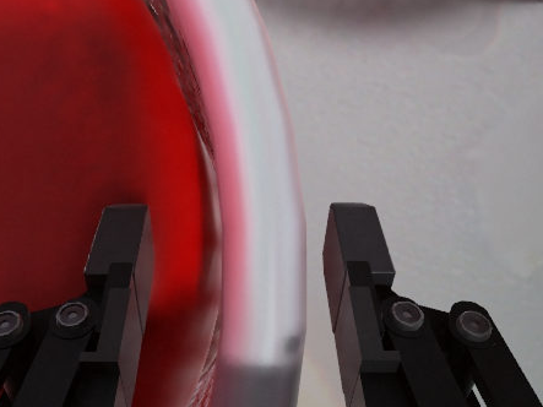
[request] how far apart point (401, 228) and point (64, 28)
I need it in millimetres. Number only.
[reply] 265
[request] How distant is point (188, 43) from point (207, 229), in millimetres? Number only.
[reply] 43
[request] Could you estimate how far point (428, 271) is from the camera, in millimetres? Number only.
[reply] 350
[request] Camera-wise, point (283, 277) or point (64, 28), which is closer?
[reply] point (283, 277)
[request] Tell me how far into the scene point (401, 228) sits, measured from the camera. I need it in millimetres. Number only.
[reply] 354
